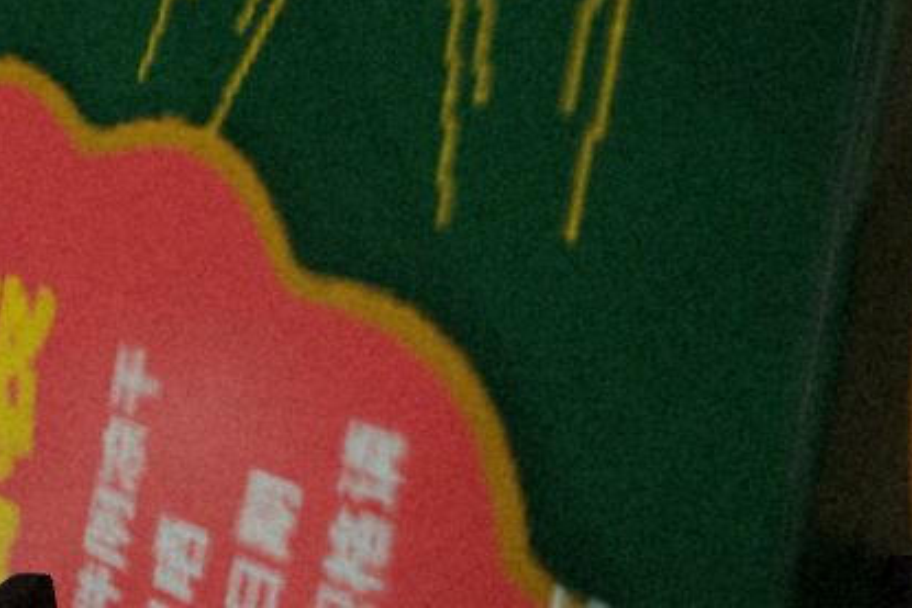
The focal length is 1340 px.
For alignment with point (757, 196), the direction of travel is right.
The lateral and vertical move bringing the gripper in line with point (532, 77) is 0.6 centimeters to the right and 4.0 centimeters up.
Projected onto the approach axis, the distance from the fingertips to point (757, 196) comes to 0.7 centimeters.
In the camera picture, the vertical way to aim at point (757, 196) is up.
